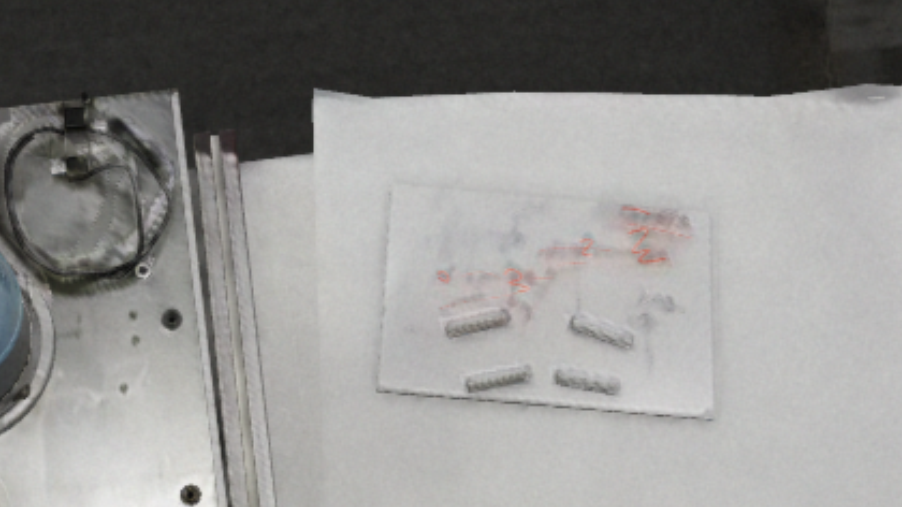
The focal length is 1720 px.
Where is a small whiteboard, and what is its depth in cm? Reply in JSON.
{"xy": [473, 258], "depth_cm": 157.8}
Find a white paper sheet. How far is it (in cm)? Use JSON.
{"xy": [842, 261], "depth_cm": 160.9}
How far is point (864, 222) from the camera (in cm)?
162.5
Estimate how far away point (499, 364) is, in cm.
154.1
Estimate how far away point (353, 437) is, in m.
1.513
